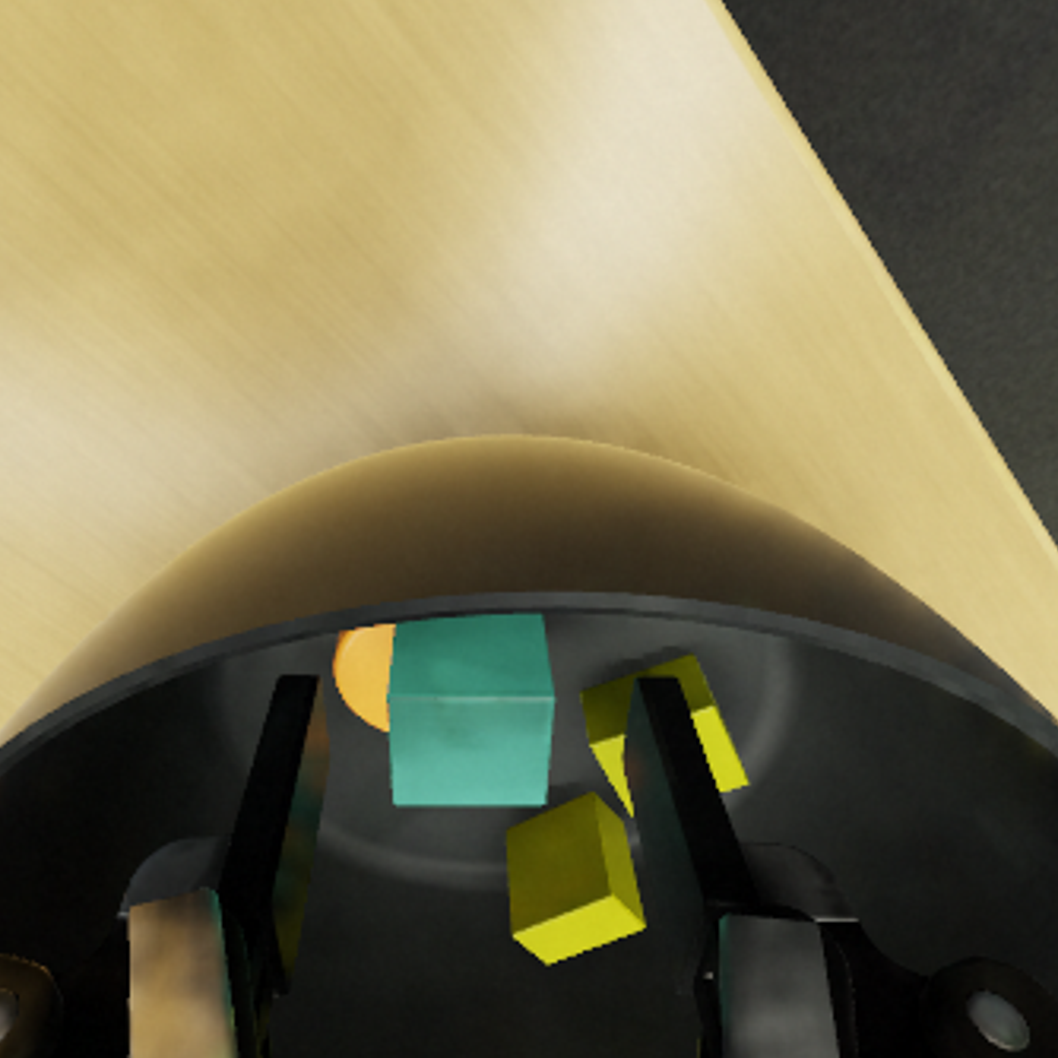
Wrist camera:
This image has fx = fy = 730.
How far off is the yellow block at (565, 844) from whoever took this picture? A rough figure will do. Reply in plain English. Answer: Roughly 17 cm.
How wide is the yellow block at (565, 844), for grasping purposes? A rough figure will do. Reply in plain English. Answer: About 3 cm across.
